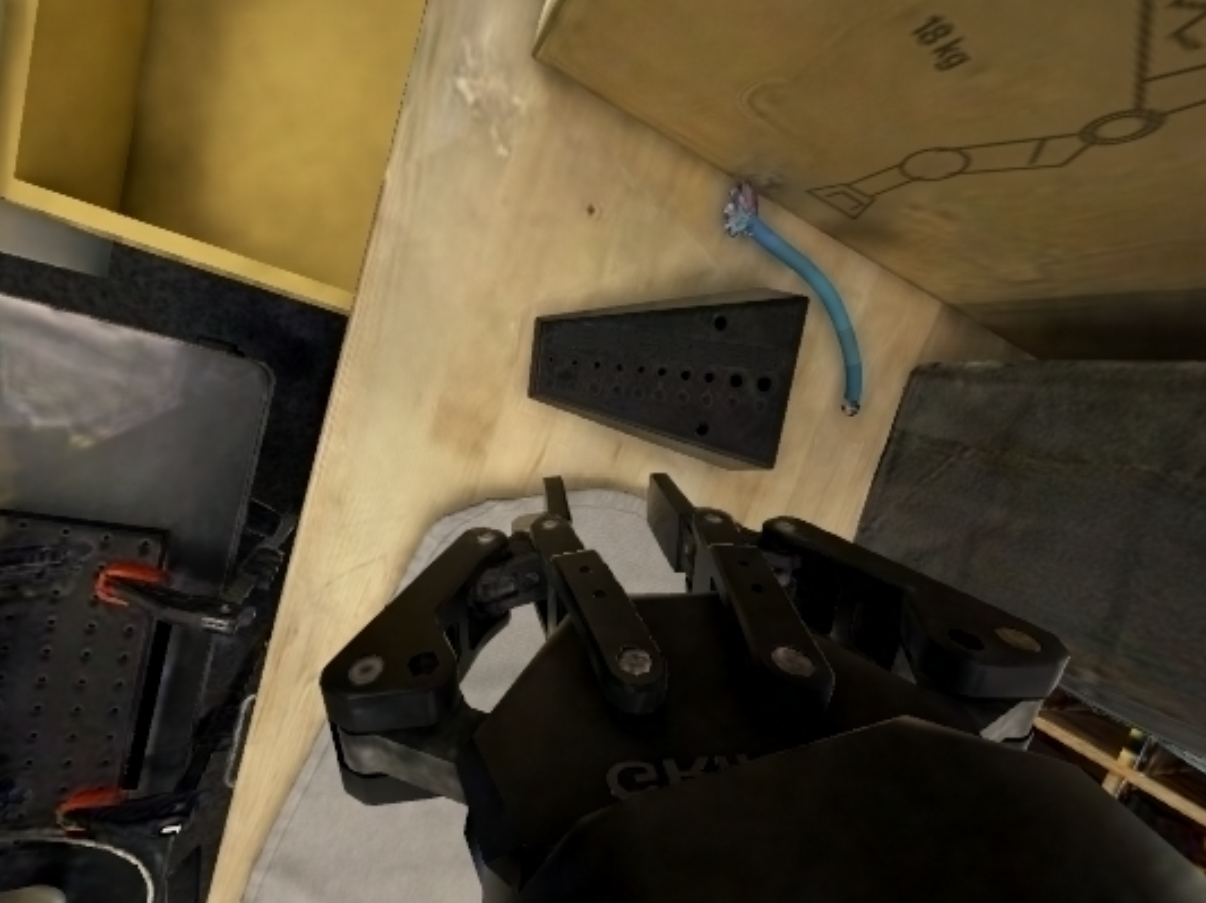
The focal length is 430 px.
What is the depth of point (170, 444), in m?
0.35
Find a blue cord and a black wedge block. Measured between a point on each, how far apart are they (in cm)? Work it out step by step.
Blue cord: pixel (831, 299), depth: about 36.1 cm
Black wedge block: pixel (600, 367), depth: about 30.0 cm
Gap in the image plane: about 21.4 cm
Depth gap = 36.1 - 30.0 = 6.1 cm
Total distance = sqrt(gap in the image plane^2 + depth gap^2) = sqrt(21.4^2 + 6.1^2) = 22.3 cm
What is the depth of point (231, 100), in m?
0.35
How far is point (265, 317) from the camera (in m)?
0.98
